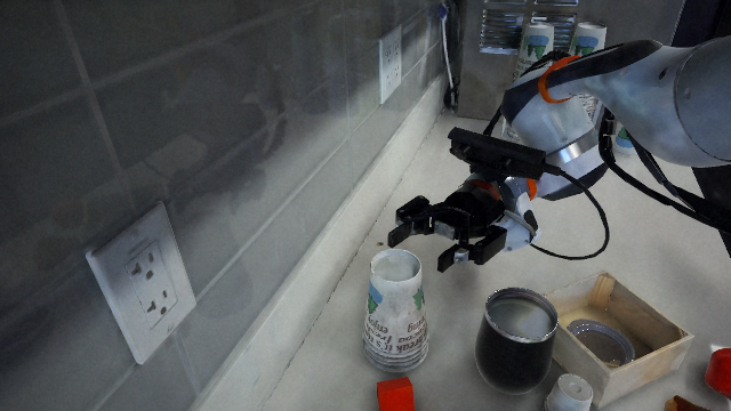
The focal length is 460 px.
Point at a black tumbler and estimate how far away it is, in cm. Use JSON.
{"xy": [516, 339], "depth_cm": 49.2}
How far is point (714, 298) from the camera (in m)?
0.683
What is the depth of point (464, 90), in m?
1.236
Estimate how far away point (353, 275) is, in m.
0.748
